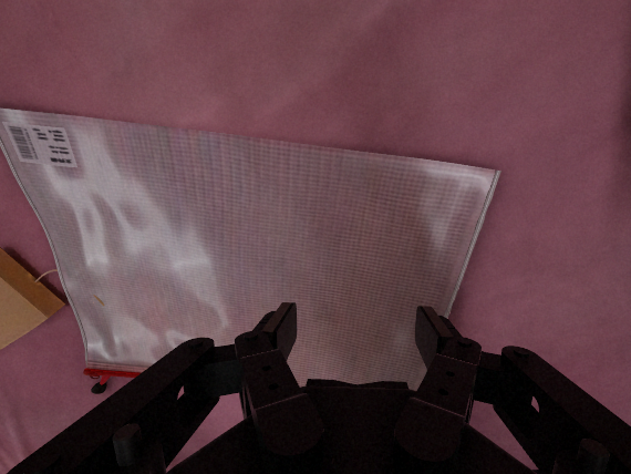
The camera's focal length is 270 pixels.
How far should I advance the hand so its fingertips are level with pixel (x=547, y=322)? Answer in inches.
2.5
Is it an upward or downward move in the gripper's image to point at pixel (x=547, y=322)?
down
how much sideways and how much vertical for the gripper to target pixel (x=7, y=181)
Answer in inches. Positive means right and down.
(-10.9, -3.1)
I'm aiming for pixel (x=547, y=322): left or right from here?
right
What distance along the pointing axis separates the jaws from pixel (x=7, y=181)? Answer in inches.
3.2
